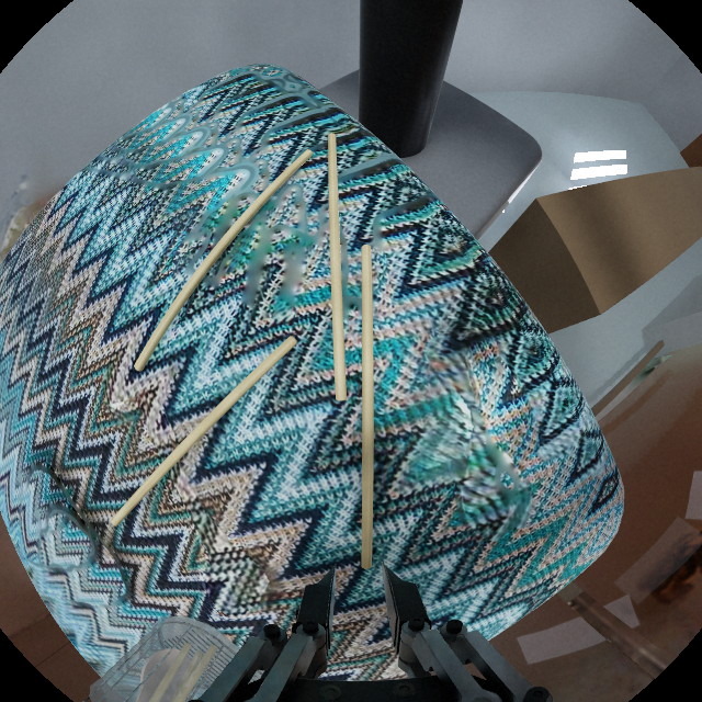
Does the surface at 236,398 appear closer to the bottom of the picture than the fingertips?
No.
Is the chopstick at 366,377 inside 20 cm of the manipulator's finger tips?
yes
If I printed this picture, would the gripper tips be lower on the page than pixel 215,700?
No.
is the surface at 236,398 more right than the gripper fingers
no
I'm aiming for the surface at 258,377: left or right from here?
It's left for the surface at 258,377.
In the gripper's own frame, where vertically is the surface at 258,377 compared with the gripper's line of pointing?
Offset is 10 cm up.
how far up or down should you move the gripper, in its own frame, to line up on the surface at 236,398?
You need 9 cm up.
